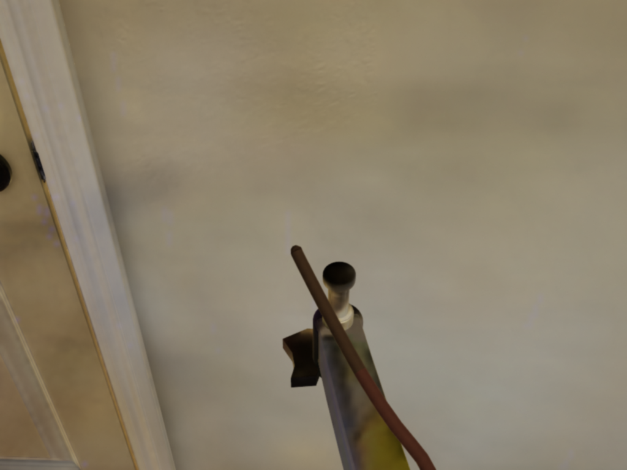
The distance between the lens and the point at column 139, row 34 is 0.631 metres.
Between the point at column 553, row 374 and the point at column 621, row 268, the greater distance from the camera belongs to the point at column 553, row 374.
The actual distance between the point at column 248, row 442 and the point at column 480, row 402 is close to 0.402 metres.
Between the point at column 272, row 194 and the point at column 148, row 426, the one that comes first in depth is the point at column 272, row 194.
The point at column 480, row 402 has a depth from the camera of 1.015 metres.
Along the camera's viewing axis, the point at column 248, row 442 is 1.105 metres out.
